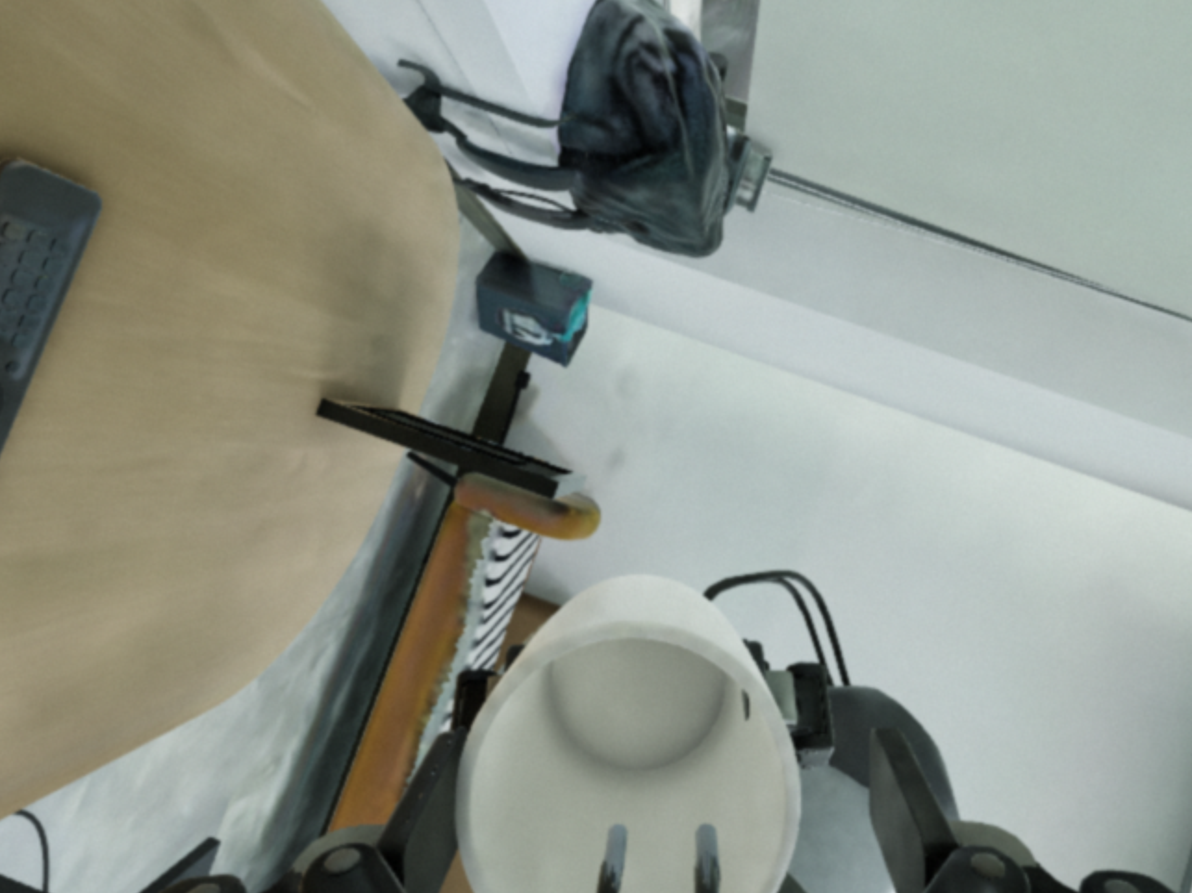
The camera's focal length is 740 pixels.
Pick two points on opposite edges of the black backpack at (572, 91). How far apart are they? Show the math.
Real size: about 34.7 cm
Edges: (543, 224), (592, 5)
Size in pixels = sqrt((592 - 543)^2 + (224 - 5)^2) = 224 px
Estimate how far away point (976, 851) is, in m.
0.12
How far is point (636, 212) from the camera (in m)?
1.12
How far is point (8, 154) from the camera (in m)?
0.29
